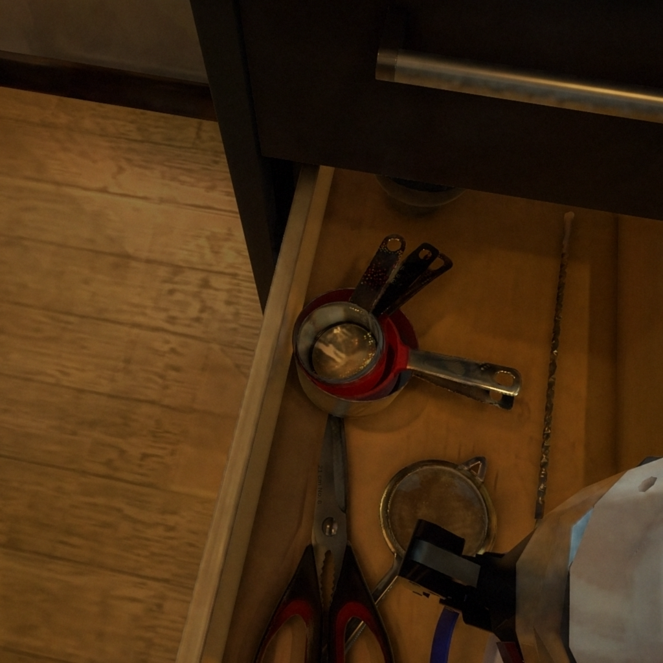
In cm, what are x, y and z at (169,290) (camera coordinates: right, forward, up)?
(-30.9, 115.6, 7.8)

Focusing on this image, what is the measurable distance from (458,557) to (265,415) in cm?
15.6

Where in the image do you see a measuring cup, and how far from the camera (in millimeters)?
(343, 337), 434 millimeters

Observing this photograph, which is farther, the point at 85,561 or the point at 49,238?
the point at 49,238

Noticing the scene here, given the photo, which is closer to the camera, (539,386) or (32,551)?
(539,386)

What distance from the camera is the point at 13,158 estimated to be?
1272 millimetres

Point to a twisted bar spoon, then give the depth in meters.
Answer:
[546,434], 0.436 meters

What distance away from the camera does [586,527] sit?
0.487ft

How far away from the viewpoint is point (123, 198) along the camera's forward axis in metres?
1.236

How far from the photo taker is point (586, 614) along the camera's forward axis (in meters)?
0.136

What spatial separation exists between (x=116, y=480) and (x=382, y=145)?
84.5 cm

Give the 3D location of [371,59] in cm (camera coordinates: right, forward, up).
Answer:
(2.0, 30.5, 13.7)

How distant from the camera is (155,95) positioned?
1324 mm

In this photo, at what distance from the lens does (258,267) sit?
1.748 feet

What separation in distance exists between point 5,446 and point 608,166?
3.406 feet

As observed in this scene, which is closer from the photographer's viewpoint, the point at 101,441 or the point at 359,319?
the point at 359,319

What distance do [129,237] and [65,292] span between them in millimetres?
160

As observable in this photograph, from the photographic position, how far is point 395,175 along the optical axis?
38.4 cm

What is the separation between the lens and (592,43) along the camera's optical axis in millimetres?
273
